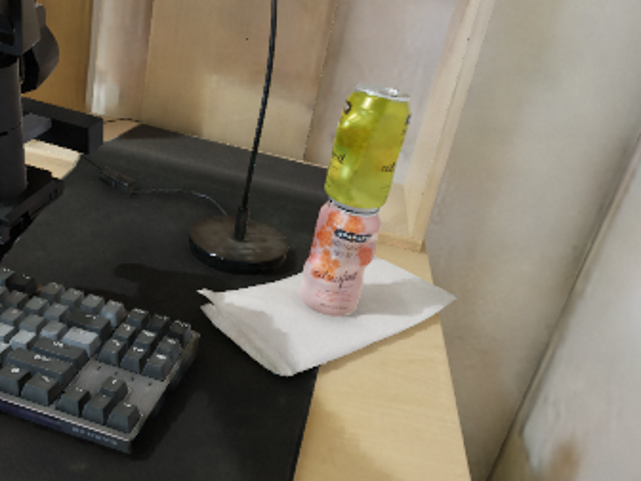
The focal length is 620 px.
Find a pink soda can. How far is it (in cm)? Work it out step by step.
Position in the image: (344, 252)
Opposite edges: (311, 250), (365, 265)
Size in the image = √((365 − 311)² + (265 − 250)²) = 56 px
True size ≈ 5.9 cm
Distance from the camera = focal length × true size / size in the image = 620 × 5.9 / 56 = 65.3 cm
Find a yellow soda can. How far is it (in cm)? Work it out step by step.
Position in the image: (380, 125)
Opposite edges: (348, 209), (384, 87)
Size in the image = √((384 − 348)² + (209 − 87)²) = 127 px
True size ≈ 12.6 cm
Distance from the camera = focal length × true size / size in the image = 620 × 12.6 / 127 = 61.5 cm
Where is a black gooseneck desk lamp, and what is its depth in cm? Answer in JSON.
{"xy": [224, 235], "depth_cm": 75.3}
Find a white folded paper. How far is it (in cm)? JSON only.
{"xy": [287, 342], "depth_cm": 59.2}
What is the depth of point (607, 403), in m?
0.96
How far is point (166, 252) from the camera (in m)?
0.73
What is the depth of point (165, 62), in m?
1.09
